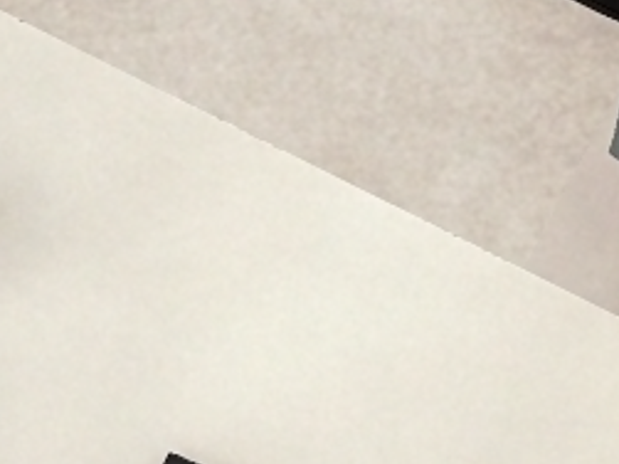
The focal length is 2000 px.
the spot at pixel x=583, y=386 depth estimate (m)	1.2
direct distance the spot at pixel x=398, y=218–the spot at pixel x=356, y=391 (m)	0.1
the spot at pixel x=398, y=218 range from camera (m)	1.2
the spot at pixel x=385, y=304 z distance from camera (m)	1.2
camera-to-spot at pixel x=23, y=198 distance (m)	1.2
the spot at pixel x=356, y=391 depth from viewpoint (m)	1.2
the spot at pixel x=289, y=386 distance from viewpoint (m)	1.2
